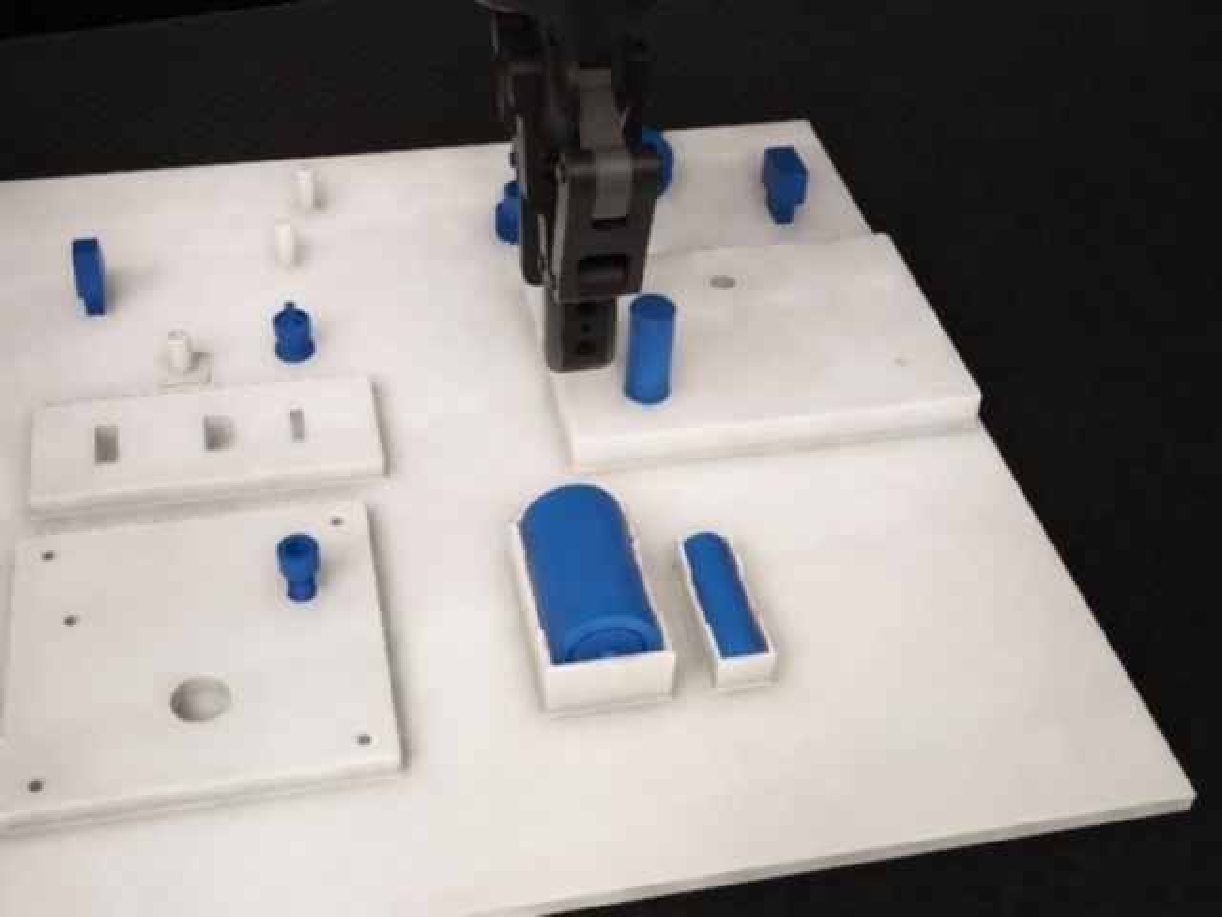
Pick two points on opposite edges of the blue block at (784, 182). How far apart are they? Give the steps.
Real size ≈ 3.1 cm
Edges: (784, 147), (784, 223)
Apparent size = 223 − 147 = 76 px
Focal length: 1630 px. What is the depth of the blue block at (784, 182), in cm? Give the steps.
Depth = focal length × real size / apparent size = 1630 × 3.1 / 76 = 66.5 cm
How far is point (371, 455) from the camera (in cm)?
55.4
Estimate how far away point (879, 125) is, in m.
0.76
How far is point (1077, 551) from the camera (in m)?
0.55
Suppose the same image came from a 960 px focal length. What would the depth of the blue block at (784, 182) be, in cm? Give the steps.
Depth = focal length × real size / apparent size = 960 × 3.1 / 76 = 39.2 cm
